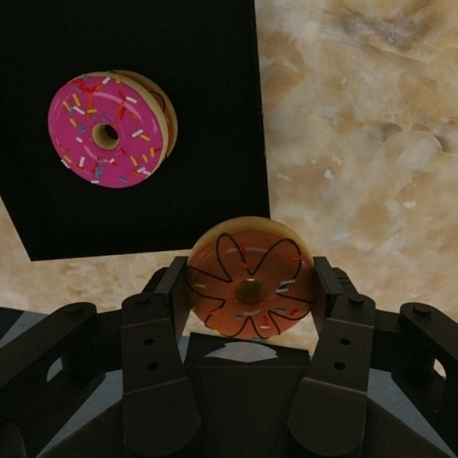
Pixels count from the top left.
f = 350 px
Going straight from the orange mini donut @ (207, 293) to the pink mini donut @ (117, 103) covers 0.095 metres.
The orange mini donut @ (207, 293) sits 0.138 metres from the camera.
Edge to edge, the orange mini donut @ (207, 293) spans 0.050 metres.
